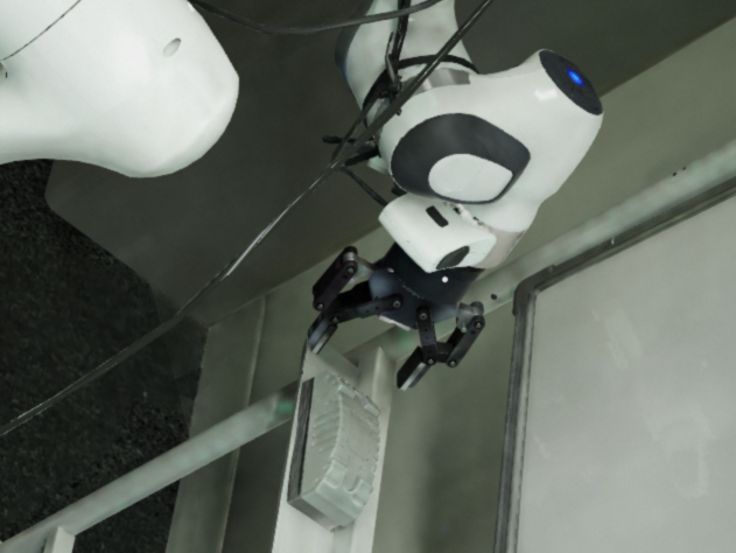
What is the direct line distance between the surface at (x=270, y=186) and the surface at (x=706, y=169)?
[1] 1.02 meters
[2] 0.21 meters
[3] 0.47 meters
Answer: 1
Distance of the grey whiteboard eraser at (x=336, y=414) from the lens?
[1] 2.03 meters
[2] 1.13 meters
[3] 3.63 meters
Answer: 1
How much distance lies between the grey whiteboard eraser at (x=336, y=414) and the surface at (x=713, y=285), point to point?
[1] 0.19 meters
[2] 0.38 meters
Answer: 2
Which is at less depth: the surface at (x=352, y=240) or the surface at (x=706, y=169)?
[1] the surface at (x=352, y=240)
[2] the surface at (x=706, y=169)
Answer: 2
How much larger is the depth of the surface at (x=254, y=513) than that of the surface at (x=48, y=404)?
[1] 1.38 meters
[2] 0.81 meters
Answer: 1
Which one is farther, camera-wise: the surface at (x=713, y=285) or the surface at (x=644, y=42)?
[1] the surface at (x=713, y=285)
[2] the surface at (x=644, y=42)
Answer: 2
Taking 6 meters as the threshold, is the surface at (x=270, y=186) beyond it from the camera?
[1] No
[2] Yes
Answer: 1
